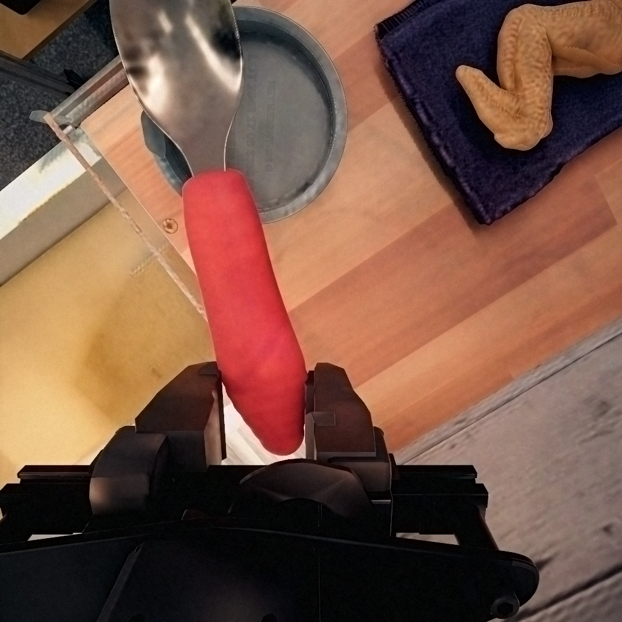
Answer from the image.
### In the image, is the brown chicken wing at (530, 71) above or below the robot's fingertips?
In the image, the brown chicken wing at (530, 71) is above the robot's fingertips.

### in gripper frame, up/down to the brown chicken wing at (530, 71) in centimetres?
10.6 centimetres up in the tool frame.

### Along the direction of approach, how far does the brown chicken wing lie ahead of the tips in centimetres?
Around 8.4 centimetres to go.

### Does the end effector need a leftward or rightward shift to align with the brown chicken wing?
Right, that's it.

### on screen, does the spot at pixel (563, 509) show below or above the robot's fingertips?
In the photo, the spot at pixel (563, 509) is below the robot's fingertips.

